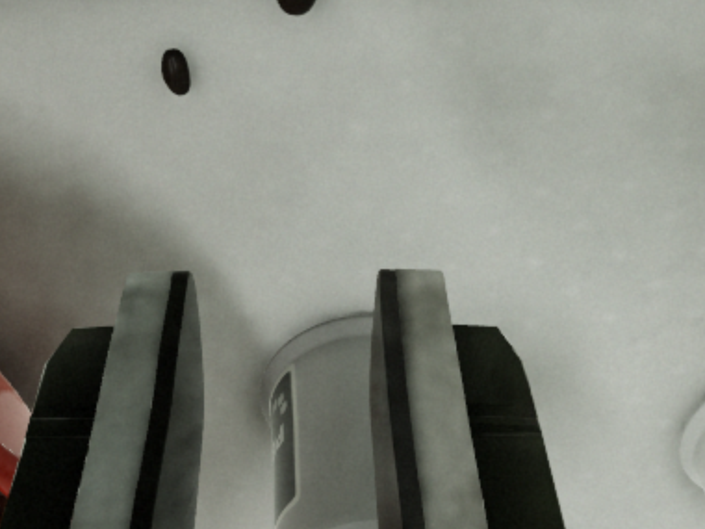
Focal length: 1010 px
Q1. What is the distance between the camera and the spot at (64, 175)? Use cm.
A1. 18

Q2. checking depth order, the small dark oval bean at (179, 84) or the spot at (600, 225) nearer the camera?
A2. small dark oval bean at (179, 84)

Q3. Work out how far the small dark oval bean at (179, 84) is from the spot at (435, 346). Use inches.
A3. 4

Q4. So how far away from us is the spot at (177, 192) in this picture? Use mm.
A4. 188

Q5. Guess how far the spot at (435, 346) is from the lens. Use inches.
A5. 4

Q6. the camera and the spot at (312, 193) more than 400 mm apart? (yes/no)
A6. no

